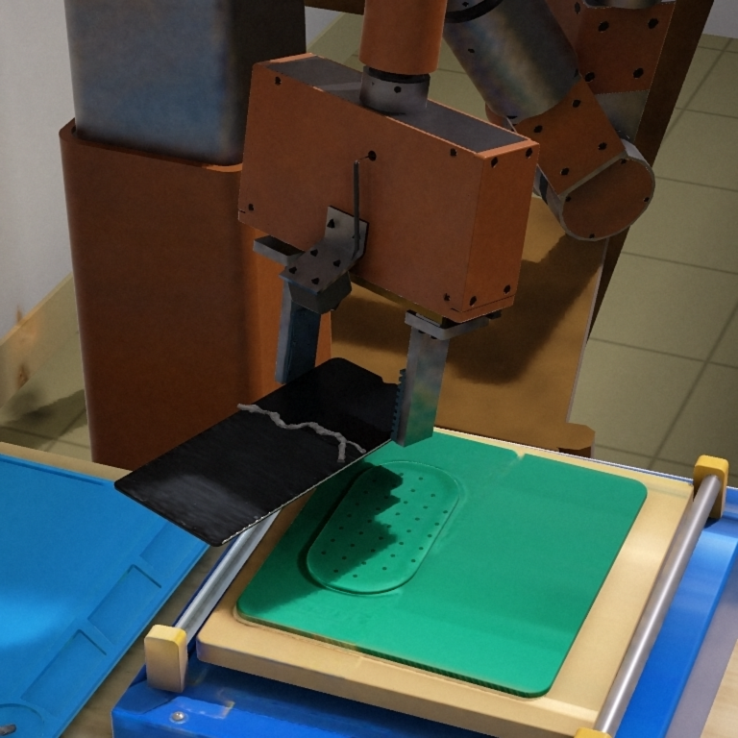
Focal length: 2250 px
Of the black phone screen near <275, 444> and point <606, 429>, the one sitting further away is point <606, 429>.
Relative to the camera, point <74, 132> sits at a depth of 1.49 metres.
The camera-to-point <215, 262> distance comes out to 1.47 metres.
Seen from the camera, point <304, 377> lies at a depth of 1.22 metres.
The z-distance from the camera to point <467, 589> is 1.13 metres.
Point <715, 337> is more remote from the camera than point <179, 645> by 1.86 metres.
